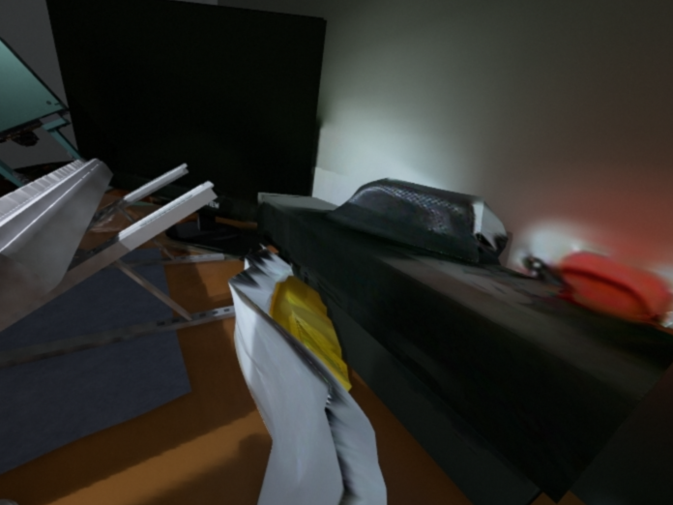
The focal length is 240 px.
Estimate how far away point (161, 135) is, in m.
0.451
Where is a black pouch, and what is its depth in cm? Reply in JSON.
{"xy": [469, 235], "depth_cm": 17.2}
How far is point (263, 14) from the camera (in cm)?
36.3
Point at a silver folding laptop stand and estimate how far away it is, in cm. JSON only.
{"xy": [120, 245], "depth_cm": 19.8}
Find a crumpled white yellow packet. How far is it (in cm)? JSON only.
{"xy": [317, 482], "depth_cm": 10.0}
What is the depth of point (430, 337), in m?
0.132
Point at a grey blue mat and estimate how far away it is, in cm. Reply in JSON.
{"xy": [14, 401], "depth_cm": 16.7}
